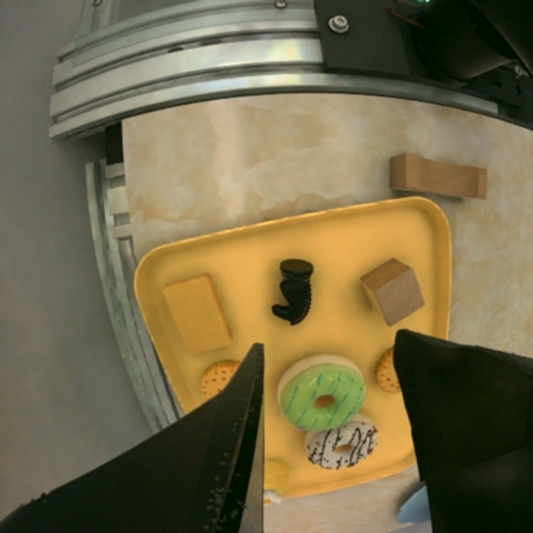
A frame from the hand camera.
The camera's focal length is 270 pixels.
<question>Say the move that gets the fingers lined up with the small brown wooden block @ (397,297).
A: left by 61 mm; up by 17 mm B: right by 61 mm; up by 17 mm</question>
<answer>B</answer>
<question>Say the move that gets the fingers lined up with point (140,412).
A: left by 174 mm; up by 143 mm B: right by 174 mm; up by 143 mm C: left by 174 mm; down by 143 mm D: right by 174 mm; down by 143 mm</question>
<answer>C</answer>
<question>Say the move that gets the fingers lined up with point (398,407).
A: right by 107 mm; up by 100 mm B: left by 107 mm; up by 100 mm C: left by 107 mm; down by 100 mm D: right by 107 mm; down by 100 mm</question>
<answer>D</answer>
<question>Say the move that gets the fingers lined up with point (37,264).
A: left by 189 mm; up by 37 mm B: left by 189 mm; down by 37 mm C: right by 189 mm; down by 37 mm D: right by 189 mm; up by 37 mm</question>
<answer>A</answer>
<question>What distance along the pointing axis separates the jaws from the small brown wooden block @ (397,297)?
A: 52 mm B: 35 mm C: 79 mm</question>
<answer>C</answer>
